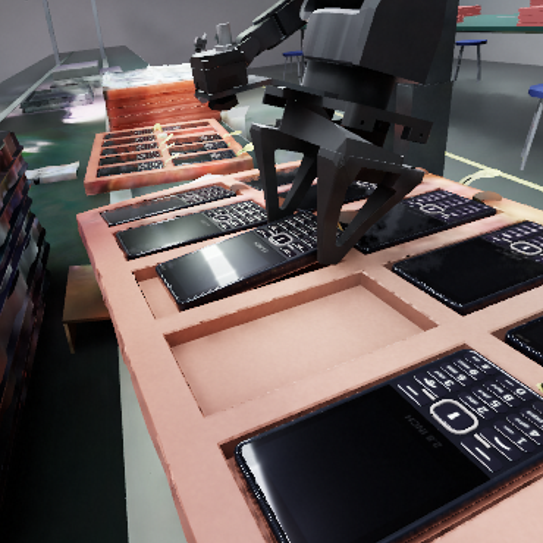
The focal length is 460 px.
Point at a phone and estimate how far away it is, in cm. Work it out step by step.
Position in the image: (421, 474)
Opposite edges: (399, 375), (459, 519)
Span in pixels = √((459 - 399)² + (519 - 375)²) = 156 px
Real span ≈ 5.8 cm
Depth = focal length · real span / span in pixels = 460 · 5.8 / 156 = 17.1 cm
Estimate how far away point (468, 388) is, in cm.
19.6
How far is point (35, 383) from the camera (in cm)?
41.2
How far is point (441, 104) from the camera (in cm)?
78.3
